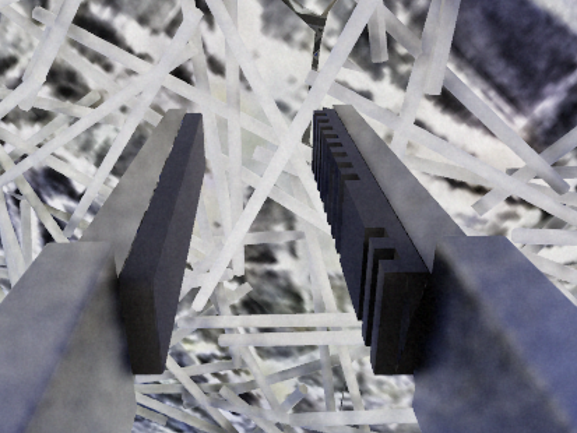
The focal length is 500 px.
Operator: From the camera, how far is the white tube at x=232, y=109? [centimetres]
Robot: 14.4 cm
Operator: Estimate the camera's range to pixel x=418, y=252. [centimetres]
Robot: 4.8 cm
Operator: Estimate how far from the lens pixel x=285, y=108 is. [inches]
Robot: 6.5 in
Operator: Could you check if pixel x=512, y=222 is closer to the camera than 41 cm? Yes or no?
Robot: yes
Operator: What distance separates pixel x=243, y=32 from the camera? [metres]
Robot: 0.152 m
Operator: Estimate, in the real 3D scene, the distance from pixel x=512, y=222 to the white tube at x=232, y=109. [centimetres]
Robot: 10.4 cm
